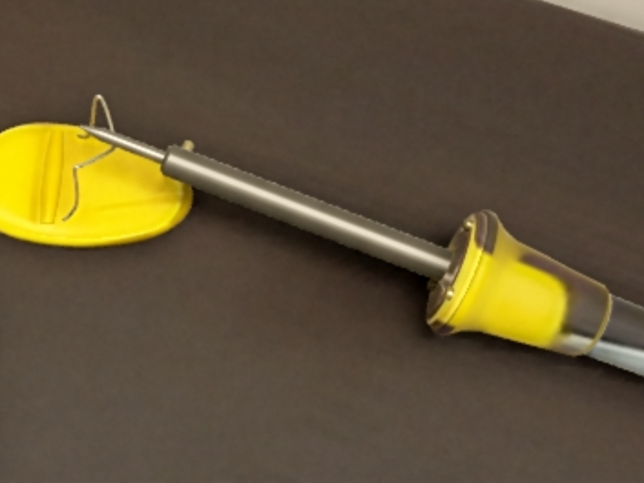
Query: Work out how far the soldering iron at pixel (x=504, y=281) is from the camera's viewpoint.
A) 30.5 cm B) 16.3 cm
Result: A)
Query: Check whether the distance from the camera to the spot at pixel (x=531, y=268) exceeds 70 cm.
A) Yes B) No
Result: B)
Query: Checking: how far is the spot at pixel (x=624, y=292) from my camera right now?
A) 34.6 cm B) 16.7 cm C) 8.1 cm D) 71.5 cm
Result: A)
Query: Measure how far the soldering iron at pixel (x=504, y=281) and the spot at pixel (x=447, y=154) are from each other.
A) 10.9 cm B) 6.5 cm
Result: B)
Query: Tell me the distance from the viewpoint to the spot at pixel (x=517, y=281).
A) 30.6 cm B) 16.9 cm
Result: A)
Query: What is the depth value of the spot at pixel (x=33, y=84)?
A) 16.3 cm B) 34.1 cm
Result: B)
